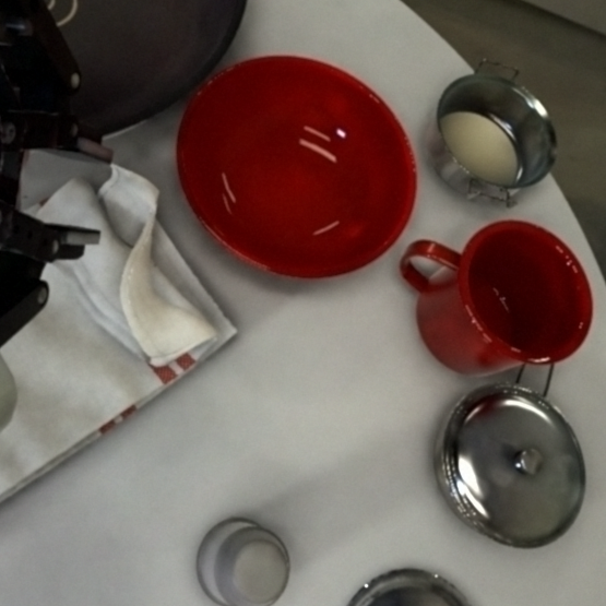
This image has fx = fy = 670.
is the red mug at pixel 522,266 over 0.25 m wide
No
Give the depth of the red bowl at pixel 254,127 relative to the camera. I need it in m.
The camera is 0.49 m from the red bowl at pixel 254,127.
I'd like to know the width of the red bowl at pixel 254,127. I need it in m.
My estimate is 0.16 m.
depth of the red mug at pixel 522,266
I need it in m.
Around 0.46 m.
